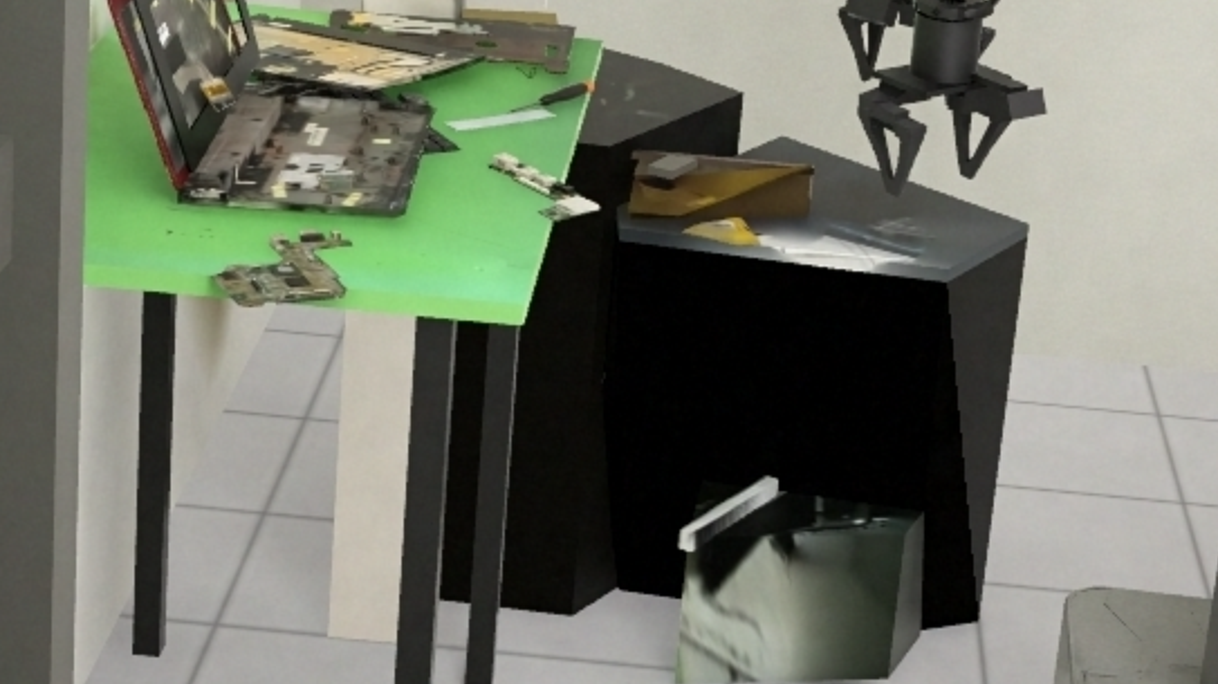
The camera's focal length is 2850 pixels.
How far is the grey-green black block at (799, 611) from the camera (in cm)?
319.9
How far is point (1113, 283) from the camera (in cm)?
420.0
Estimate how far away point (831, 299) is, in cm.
312.9
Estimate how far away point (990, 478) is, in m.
3.33
